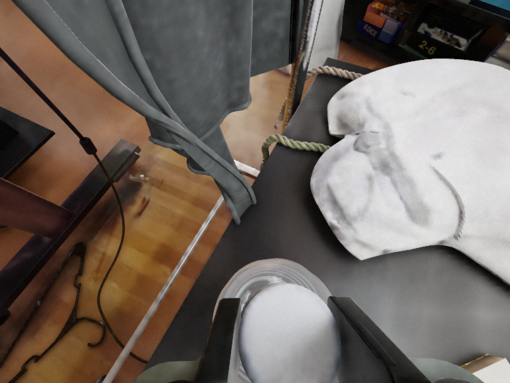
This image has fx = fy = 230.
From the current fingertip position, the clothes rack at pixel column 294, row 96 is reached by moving 5.6 cm right, 21.5 cm up and 29.0 cm forward.
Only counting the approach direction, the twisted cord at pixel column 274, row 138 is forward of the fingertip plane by 25.2 cm.
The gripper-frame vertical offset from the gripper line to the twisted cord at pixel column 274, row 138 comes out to 13.3 cm up.
